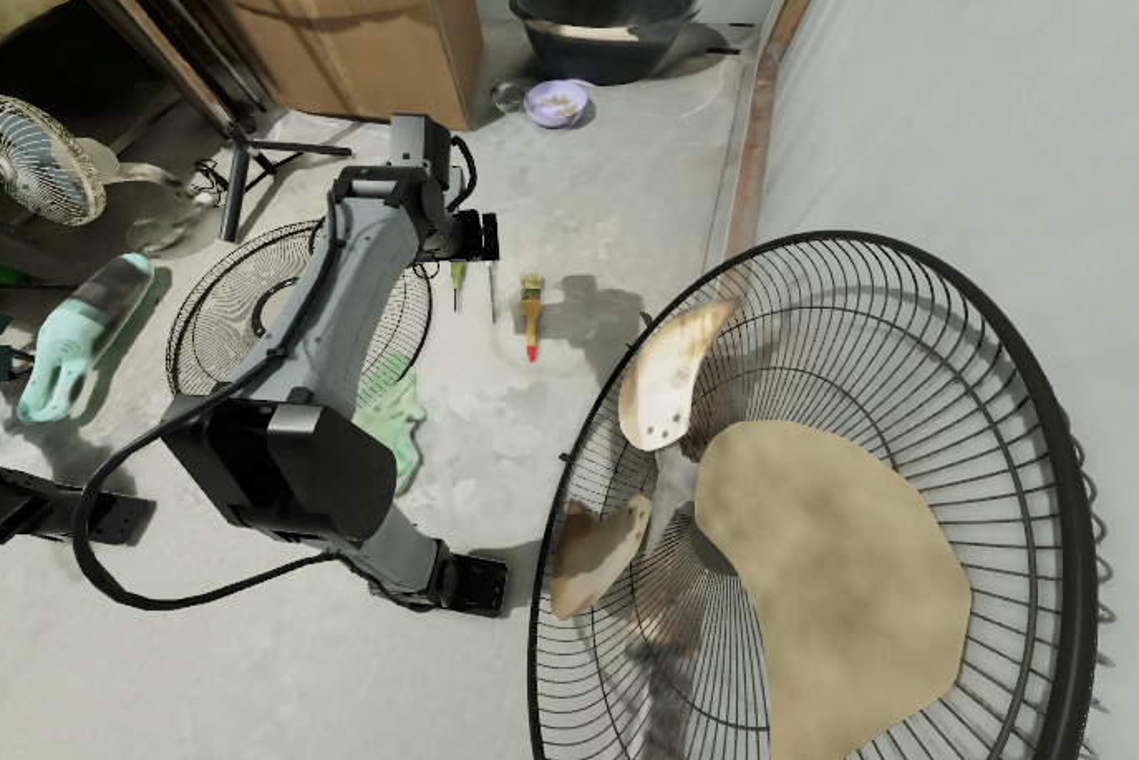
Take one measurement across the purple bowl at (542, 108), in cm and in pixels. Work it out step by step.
Real span ~ 16.7 cm
Edge pixels: (524, 105), (584, 105)
Apparent span = 584 - 524 = 60 px
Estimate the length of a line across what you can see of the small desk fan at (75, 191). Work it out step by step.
Real span ~ 18.2 cm
Edge pixels: (60, 222), (99, 143)
Apparent span = sqrt((99 - 60)**2 + (222 - 143)**2) = 88 px
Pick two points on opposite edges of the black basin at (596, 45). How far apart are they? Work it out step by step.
Real span ~ 42.2 cm
Edge pixels: (524, 26), (683, 26)
Apparent span = 683 - 524 = 159 px
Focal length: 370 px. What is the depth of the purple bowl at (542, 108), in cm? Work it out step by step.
Depth = focal length * real span / apparent span = 370 * 16.7 / 60 = 103.0 cm
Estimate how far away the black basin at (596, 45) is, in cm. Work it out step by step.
Depth = focal length * real span / apparent span = 370 * 42.2 / 159 = 98.2 cm
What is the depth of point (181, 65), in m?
0.731
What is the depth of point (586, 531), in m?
0.511
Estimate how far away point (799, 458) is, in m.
0.283
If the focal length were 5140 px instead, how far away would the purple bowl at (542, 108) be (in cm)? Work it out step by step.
Depth = focal length * real span / apparent span = 5140 * 16.7 / 60 = 1430.6 cm
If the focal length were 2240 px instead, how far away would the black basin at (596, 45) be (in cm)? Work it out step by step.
Depth = focal length * real span / apparent span = 2240 * 42.2 / 159 = 594.5 cm
